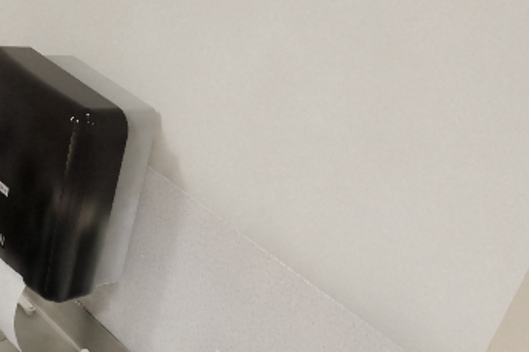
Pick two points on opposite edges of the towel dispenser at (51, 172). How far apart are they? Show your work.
True size ≈ 43.4 cm
Edges: (27, 287), (76, 58)
Size in pixels = √((76 − 27)² + (287 − 58)²) = 234 px
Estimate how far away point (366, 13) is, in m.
1.05
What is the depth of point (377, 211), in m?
1.10
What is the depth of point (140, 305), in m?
1.50
